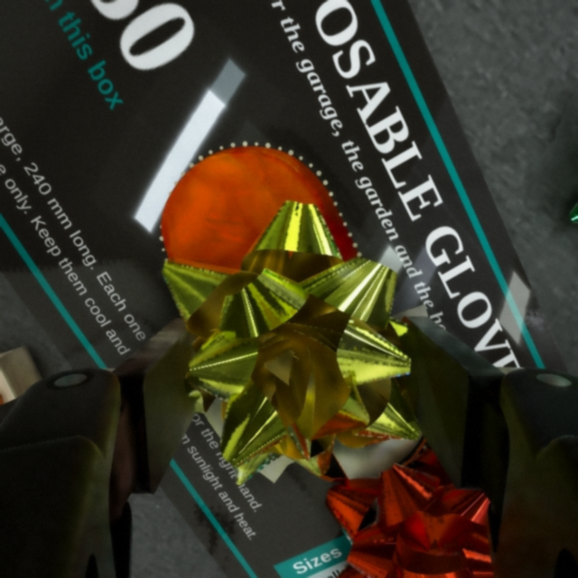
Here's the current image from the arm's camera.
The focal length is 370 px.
[request] In terms of distance to the camera, which is greater: the surface at (242, 380) or the surface at (513, 261)?
[reply] The surface at (513, 261)
[request] What depth does the camera see the surface at (329, 191) at (inches)?
[reply] 4.0 inches
[request] Next: the surface at (276, 158) or the surface at (232, 320), which is closer to the camera?
[reply] The surface at (232, 320)
[request] Tell me: the gold bow at (326, 356) or the surface at (343, 482), which is nearer the camera?
[reply] The gold bow at (326, 356)
